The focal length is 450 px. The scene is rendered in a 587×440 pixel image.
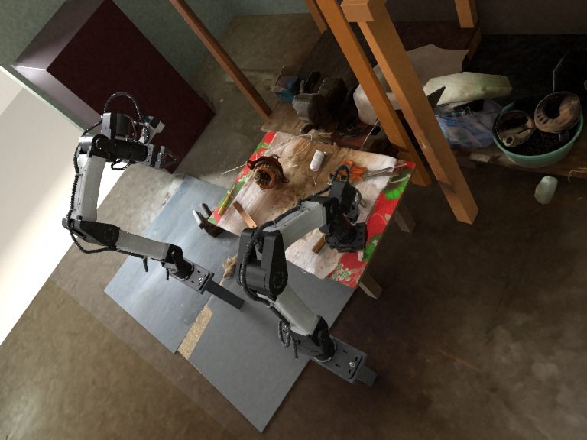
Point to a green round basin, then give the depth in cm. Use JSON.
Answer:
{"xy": [538, 160], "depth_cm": 127.3}

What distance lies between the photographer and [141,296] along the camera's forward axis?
2.10 m

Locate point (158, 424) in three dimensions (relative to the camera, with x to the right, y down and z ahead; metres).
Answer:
(-0.519, 0.787, 1.717)

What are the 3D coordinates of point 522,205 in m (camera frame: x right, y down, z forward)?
(0.749, -0.049, 1.461)

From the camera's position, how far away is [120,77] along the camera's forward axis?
211.5 cm

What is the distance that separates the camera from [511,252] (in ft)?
4.60

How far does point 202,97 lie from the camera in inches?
97.37

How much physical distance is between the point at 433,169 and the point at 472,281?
402 mm

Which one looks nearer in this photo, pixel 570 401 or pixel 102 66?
pixel 570 401

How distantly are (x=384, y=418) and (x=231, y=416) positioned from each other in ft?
1.83

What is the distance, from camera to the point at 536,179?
58.28 inches

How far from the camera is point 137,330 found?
2.02m

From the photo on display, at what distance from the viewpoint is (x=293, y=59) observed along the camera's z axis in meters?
2.47

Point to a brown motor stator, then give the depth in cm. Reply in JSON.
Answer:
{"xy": [267, 168], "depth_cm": 148.5}

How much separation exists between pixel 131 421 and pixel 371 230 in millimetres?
1266

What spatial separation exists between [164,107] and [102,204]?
76.5cm

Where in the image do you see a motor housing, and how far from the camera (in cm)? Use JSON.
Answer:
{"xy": [569, 104], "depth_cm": 121.3}

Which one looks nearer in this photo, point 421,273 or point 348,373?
point 348,373

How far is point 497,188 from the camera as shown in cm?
153.1

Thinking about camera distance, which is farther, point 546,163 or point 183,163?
point 183,163
